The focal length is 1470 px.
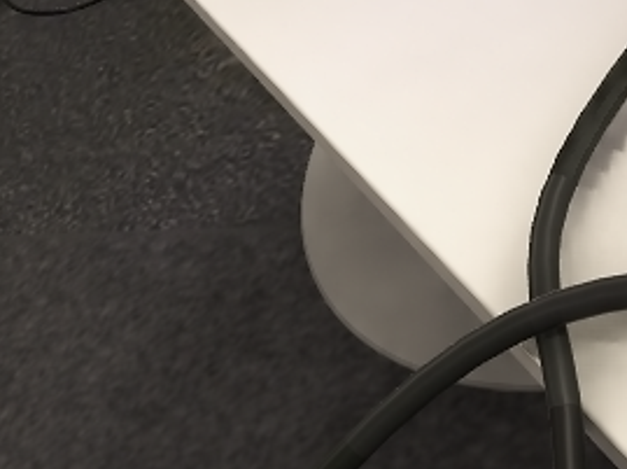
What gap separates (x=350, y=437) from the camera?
0.283 meters

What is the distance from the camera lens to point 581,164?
28.5 centimetres

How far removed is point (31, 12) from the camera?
2.203 metres

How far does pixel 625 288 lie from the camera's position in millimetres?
259

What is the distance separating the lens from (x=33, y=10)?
2200 millimetres

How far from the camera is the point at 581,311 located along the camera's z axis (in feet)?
0.864

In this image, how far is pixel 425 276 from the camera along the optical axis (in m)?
1.409

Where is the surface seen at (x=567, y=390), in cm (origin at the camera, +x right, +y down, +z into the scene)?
(4.5, 2.8, 26.5)

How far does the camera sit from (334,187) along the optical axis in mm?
1563

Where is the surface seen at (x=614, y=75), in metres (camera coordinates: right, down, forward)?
(0.057, -0.030, 0.289)

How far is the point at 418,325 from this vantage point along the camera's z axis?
1372 mm

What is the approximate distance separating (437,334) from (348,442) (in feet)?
3.532

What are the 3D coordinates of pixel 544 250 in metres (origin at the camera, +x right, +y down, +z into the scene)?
(0.042, 0.003, 0.278)
